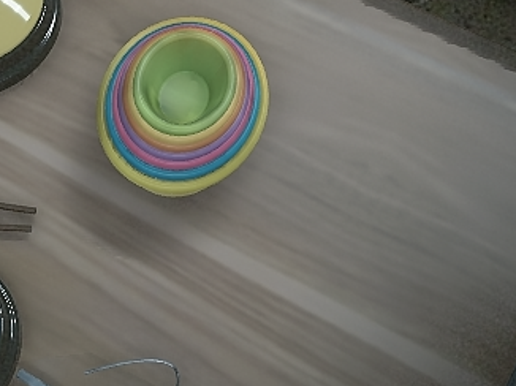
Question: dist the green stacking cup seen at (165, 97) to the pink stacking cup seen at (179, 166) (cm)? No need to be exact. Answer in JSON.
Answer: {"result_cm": 4}

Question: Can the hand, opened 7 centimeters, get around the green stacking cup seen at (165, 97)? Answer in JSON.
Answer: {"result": true}

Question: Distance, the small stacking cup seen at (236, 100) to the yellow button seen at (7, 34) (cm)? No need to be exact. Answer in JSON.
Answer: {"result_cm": 14}

